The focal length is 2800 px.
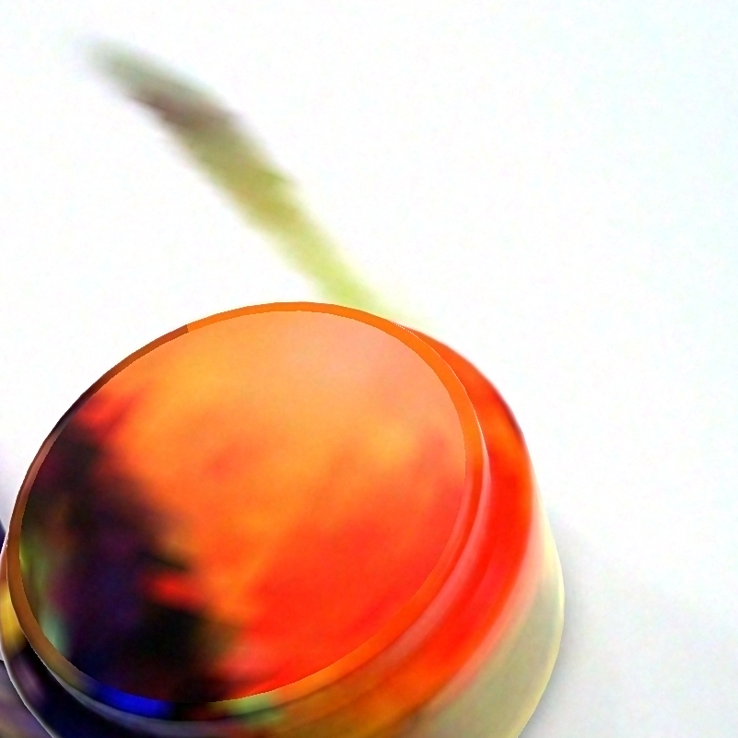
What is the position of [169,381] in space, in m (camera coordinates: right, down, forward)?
(-0.033, 0.002, 0.459)

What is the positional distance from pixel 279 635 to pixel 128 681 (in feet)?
0.081

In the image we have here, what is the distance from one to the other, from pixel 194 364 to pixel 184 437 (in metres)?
0.013

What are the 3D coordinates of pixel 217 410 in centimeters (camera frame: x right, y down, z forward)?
(-2.5, 0.7, 45.7)

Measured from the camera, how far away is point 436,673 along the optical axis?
0.452 m

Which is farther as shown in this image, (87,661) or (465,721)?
(465,721)

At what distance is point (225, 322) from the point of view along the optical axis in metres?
0.463

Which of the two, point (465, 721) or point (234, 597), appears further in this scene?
point (465, 721)

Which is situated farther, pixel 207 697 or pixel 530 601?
pixel 530 601

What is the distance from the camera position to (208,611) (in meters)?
0.443

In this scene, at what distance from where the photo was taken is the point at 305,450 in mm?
452

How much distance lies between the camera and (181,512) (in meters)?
0.450

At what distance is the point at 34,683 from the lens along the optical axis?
45.8 centimetres

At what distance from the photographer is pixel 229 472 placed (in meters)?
0.452

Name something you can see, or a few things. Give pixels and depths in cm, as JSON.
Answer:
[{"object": "jar", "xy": [263, 673], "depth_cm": 43.9}]

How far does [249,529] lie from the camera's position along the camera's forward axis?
1.470 ft

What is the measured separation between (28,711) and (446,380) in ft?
0.388

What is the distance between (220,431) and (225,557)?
2.2cm
